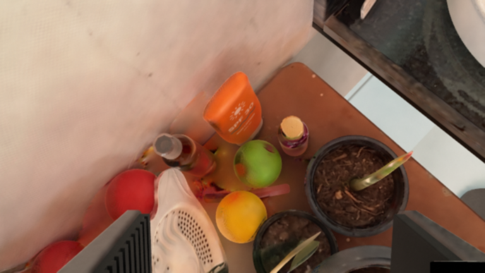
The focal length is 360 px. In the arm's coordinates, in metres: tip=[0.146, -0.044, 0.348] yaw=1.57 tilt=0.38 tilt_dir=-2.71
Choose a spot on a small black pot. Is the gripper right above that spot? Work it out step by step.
Small black pot: pixel (363, 192)
Where the gripper would land: (294, 215)
Offset right in the image ~ 0.091 m
Offset up in the image ~ 0.030 m
Image right, in the arm's axes = (cos(yaw), sin(yaw)) = (cos(1.57), sin(1.57)) = (0.001, 1.000)
Image up, in the arm's axes = (-sin(yaw), cos(yaw)) = (-1.000, 0.001)
Move = offset right * image right + offset up * image up = 0.091 * (0.001, 1.000) + 0.030 * (-1.000, 0.001) = (-0.030, 0.091) m
Target = tip + move = (0.146, -0.044) + (-0.030, 0.091) = (0.116, 0.047) m
Distance to move = sqrt((-0.030)**2 + 0.091**2) = 0.096 m
Lined up (within 0.02 m)? 0.096 >= 0.02, so no
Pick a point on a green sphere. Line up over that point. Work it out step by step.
Green sphere: pixel (263, 169)
Where the gripper would land: (294, 215)
Offset right in the image ~ -0.040 m
Offset up in the image ~ 0.061 m
Image right, in the arm's axes = (cos(yaw), sin(yaw)) = (cos(1.57), sin(1.57)) = (0.001, 1.000)
Image up, in the arm's axes = (-sin(yaw), cos(yaw)) = (-1.000, 0.001)
Move = offset right * image right + offset up * image up = -0.040 * (0.001, 1.000) + 0.061 * (-1.000, 0.001) = (-0.061, -0.040) m
Target = tip + move = (0.146, -0.044) + (-0.061, -0.040) = (0.085, -0.084) m
Distance to move = sqrt((-0.061)**2 + (-0.040)**2) = 0.073 m
Lined up to begin with (within 0.02 m)? 0.073 >= 0.02, so no
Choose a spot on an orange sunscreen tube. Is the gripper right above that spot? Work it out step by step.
Orange sunscreen tube: pixel (232, 117)
Where the gripper would land: (294, 215)
Offset right in the image ~ -0.068 m
Offset up in the image ~ 0.114 m
Image right, in the arm's axes = (cos(yaw), sin(yaw)) = (cos(1.57), sin(1.57)) = (0.001, 1.000)
Image up, in the arm's axes = (-sin(yaw), cos(yaw)) = (-1.000, 0.001)
Move = offset right * image right + offset up * image up = -0.068 * (0.001, 1.000) + 0.114 * (-1.000, 0.001) = (-0.114, -0.068) m
Target = tip + move = (0.146, -0.044) + (-0.114, -0.068) = (0.032, -0.112) m
Distance to move = sqrt((-0.114)**2 + (-0.068)**2) = 0.133 m
Lined up (within 0.02 m)? 0.133 >= 0.02, so no
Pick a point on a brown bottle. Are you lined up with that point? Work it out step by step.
Brown bottle: pixel (198, 165)
Where the gripper would land: (294, 215)
Offset right in the image ~ -0.124 m
Offset up in the image ~ 0.064 m
Image right, in the arm's axes = (cos(yaw), sin(yaw)) = (cos(1.57), sin(1.57)) = (0.001, 1.000)
Image up, in the arm's axes = (-sin(yaw), cos(yaw)) = (-1.000, 0.001)
Move = offset right * image right + offset up * image up = -0.124 * (0.001, 1.000) + 0.064 * (-1.000, 0.001) = (-0.064, -0.124) m
Target = tip + move = (0.146, -0.044) + (-0.064, -0.124) = (0.082, -0.168) m
Distance to move = sqrt((-0.064)**2 + (-0.124)**2) = 0.140 m
Lined up (within 0.02 m)? 0.140 >= 0.02, so no
